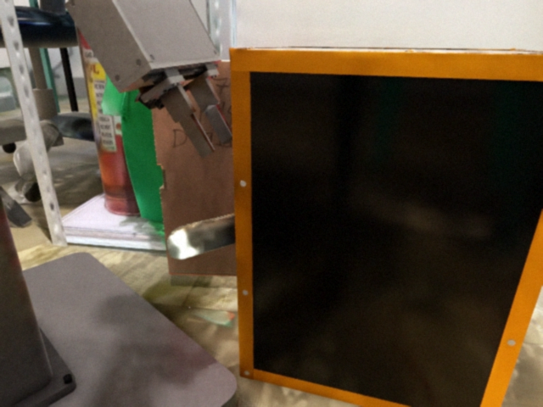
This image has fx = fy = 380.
Which is closer to where the photo was taken from, the metal shelf rack at pixel (119, 232) or the spot at (297, 369)?
[1] the metal shelf rack at pixel (119, 232)
[2] the spot at (297, 369)
=> 2
Is the camera closer to the spot at (103, 164) than to the spot at (482, 306)?
[1] No
[2] Yes
=> 1
Compute the depth of the spot at (282, 233) in camera coordinates.
[1] 16.3 inches
[2] 10.4 inches
[3] 4.2 inches
[4] 6.6 inches
=> 1
The spot at (207, 218) or the spot at (484, 383), farther from camera?
[1] the spot at (484, 383)
[2] the spot at (207, 218)
=> 2
what is distance of the spot at (25, 113) to the camera
[1] 127.3 inches
[2] 28.8 inches
[3] 60.6 inches
=> 2
